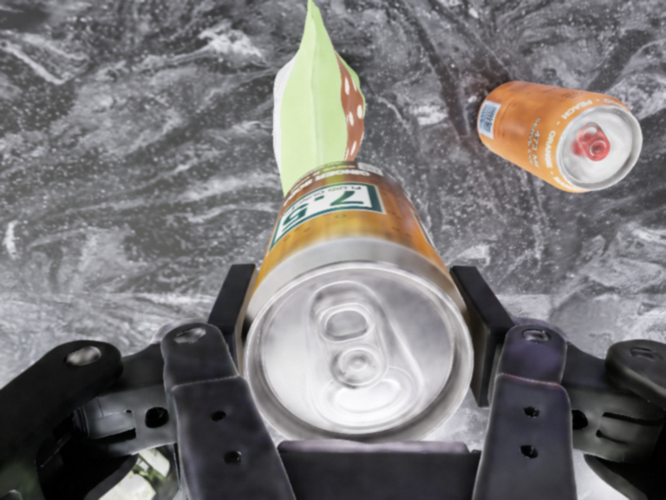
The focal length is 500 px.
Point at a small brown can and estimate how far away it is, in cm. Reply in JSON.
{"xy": [333, 319], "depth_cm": 11.5}
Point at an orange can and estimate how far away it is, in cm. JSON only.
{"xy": [523, 120], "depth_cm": 35.8}
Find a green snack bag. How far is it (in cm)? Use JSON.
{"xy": [332, 107], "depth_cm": 30.1}
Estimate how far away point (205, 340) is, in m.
0.100
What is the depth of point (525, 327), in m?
0.105
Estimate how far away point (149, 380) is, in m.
0.098
